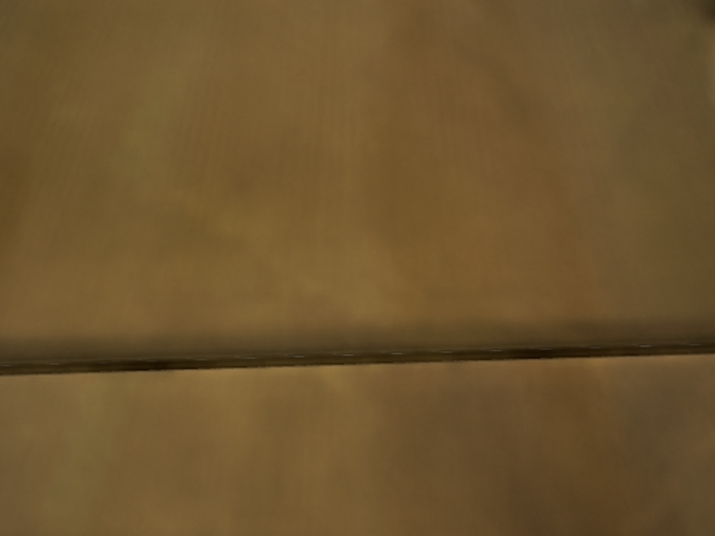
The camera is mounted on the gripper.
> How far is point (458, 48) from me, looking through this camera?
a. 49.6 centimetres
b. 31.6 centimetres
b
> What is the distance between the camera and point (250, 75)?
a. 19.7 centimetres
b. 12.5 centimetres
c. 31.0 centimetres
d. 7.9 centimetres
c
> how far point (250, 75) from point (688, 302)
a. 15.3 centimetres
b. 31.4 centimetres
a
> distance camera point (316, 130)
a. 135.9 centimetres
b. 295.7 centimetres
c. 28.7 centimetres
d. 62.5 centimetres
c
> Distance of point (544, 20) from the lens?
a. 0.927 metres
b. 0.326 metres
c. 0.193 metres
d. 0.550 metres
b
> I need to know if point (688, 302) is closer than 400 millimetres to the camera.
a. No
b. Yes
b
